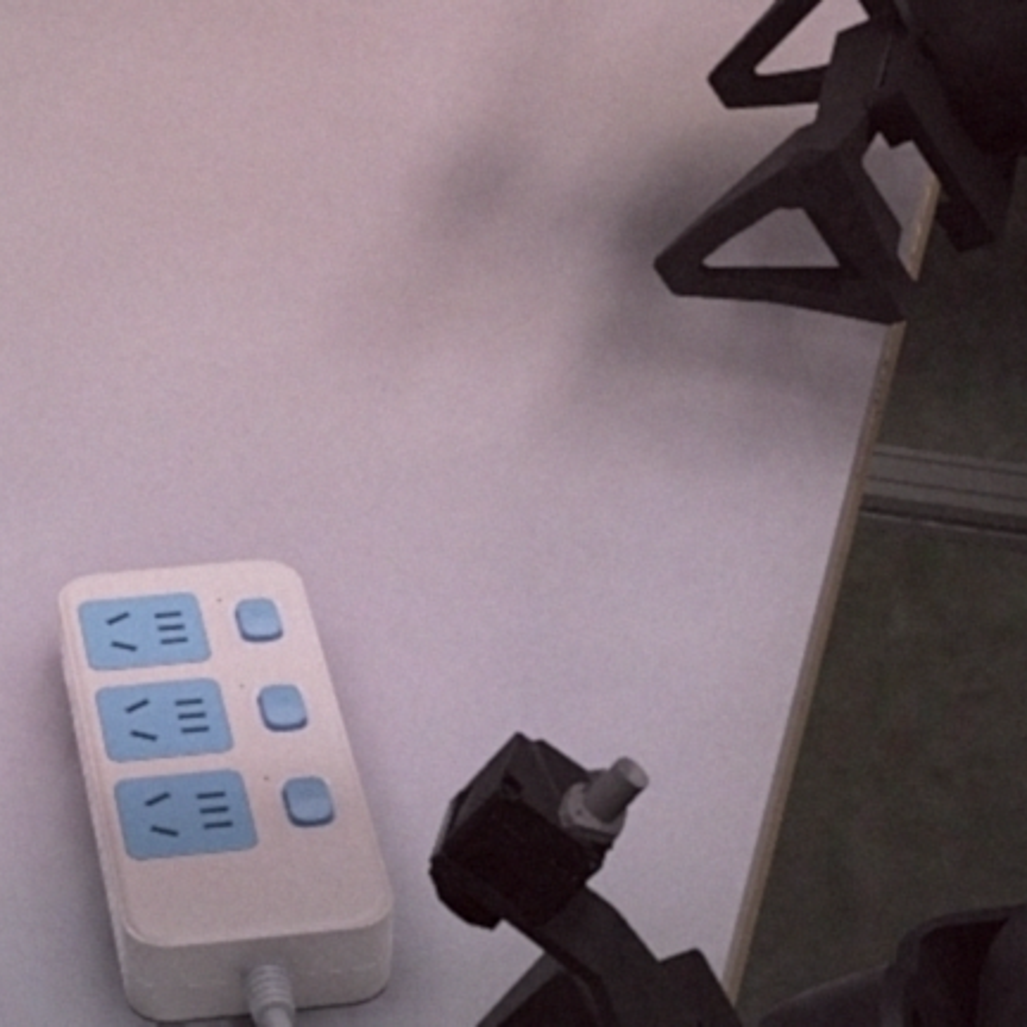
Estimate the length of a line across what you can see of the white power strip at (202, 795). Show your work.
Physical span ≈ 7.2 cm
Endpoints: (90, 817), (356, 766)
Span in pixels = √((356 − 90)² + (817 − 766)²) = 271 px
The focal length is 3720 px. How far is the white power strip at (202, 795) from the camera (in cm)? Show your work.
Depth = focal length × physical span / span in pixels = 3720 × 7.2 / 271 = 98.8 cm
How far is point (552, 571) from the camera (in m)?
1.12
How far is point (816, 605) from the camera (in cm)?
110.1
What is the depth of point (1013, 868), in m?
2.12
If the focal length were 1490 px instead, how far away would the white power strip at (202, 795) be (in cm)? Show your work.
Depth = focal length × physical span / span in pixels = 1490 × 7.2 / 271 = 39.6 cm
